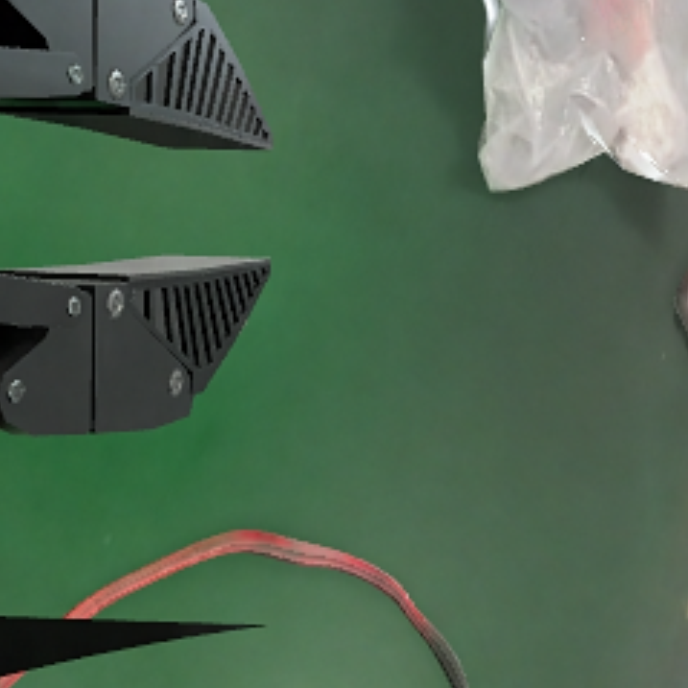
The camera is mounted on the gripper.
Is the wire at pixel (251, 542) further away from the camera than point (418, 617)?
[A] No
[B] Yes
[A]
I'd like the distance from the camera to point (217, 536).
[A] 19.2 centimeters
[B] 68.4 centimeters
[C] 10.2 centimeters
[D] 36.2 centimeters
[D]
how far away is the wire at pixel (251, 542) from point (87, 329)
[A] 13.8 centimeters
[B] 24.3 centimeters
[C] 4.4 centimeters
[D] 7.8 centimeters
[B]
